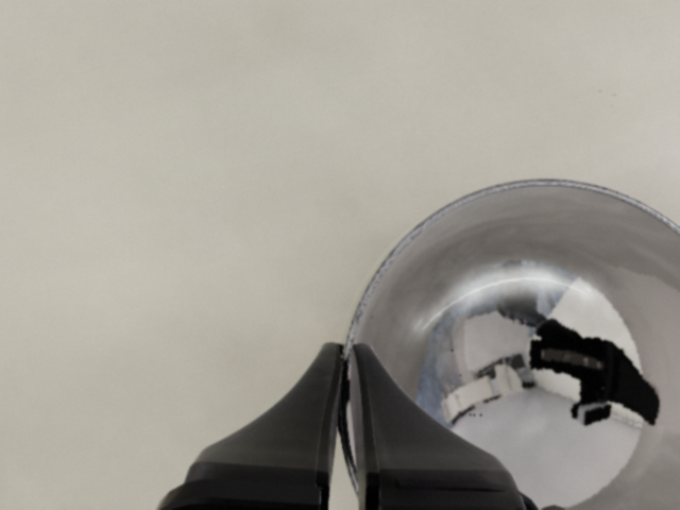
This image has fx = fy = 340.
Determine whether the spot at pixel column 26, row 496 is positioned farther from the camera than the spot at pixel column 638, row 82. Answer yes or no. no
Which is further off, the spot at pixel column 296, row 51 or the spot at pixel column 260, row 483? the spot at pixel column 296, row 51
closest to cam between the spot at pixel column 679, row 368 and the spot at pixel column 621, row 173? the spot at pixel column 679, row 368
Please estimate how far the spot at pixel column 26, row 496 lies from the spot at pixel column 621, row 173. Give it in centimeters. 41.2 centimetres
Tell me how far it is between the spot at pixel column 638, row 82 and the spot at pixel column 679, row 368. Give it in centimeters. 20.9 centimetres
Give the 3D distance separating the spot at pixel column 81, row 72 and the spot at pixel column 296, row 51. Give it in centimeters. 13.4 centimetres
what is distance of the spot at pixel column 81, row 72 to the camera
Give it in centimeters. 21.2 centimetres
